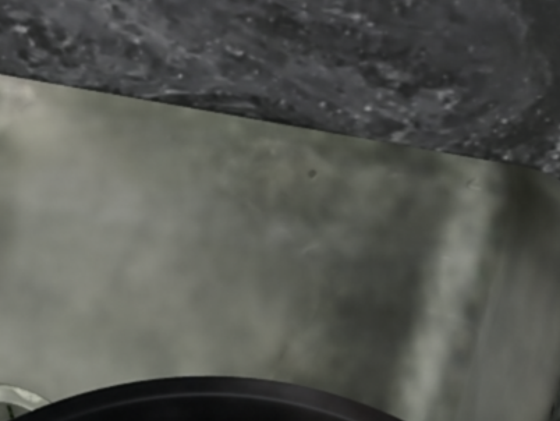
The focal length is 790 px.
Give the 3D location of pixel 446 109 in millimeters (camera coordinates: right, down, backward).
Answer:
(58, -35, -283)

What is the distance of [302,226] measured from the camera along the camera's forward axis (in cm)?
44.4

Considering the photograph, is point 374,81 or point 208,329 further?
point 208,329

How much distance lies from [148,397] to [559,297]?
0.272m

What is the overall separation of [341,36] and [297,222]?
0.180 m

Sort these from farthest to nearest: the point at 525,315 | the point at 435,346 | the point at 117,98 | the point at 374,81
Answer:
the point at 435,346
the point at 117,98
the point at 525,315
the point at 374,81

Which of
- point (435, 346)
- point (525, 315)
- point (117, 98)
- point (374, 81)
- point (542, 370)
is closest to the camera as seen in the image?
point (374, 81)

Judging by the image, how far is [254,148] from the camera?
1.420 feet

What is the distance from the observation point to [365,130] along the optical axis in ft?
0.935

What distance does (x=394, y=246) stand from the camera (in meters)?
0.446

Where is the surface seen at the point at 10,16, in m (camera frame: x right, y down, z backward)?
(-0.096, -0.069, -0.277)

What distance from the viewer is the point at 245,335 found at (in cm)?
46.3

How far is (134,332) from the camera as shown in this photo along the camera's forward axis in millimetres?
465

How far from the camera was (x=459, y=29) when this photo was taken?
0.276 m

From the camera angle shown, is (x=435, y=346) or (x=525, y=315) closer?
(x=525, y=315)

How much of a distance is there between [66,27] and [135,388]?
0.674ft

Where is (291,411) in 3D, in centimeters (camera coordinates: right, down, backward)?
(0.1, 2.6, -10.0)

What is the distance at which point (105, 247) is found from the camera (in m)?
0.450

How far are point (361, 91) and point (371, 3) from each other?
30mm

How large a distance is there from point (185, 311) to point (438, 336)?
146mm

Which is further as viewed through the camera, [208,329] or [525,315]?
[208,329]

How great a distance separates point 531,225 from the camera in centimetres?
38.1

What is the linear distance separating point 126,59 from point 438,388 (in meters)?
0.277
